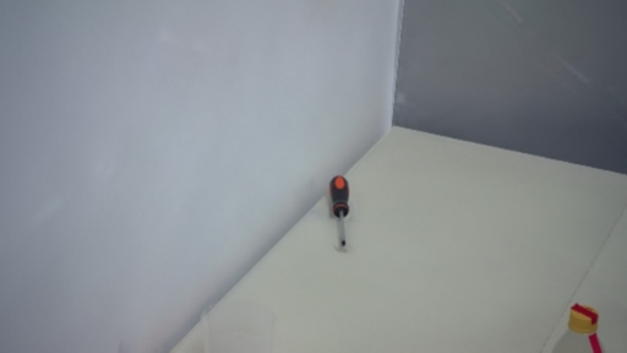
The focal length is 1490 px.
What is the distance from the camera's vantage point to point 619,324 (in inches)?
72.29

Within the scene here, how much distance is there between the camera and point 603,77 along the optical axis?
225.4 centimetres

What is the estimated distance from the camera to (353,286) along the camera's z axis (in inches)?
74.85

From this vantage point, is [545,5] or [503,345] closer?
[503,345]

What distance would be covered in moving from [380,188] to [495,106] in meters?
0.291

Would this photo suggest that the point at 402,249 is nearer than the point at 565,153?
Yes

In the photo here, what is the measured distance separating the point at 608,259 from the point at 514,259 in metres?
0.125

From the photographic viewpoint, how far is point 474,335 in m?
1.803

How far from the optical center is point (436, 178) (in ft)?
7.185

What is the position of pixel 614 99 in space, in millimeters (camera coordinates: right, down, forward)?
(455, -116, 2257)

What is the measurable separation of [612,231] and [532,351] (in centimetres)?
34.6

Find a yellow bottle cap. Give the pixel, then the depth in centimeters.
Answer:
(579, 314), 155.7 centimeters

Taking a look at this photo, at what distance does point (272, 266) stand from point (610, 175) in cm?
57.7

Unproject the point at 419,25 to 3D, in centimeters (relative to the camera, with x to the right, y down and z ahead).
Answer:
(16.7, -23.8, 234.8)

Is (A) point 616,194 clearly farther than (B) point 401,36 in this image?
No

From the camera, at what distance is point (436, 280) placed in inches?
75.63

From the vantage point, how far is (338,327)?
1.810 m

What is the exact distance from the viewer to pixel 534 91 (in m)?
2.304
